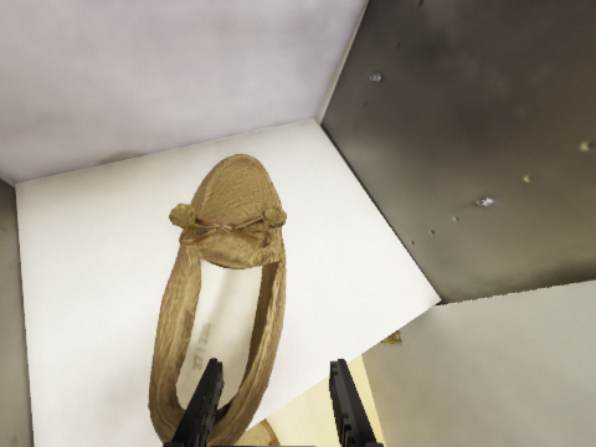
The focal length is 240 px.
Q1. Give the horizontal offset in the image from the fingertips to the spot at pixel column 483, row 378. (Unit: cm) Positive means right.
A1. +18

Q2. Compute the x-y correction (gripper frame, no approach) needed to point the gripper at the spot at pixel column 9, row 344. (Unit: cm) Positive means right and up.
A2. -20, -3

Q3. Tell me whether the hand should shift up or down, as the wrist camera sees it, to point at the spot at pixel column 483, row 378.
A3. down

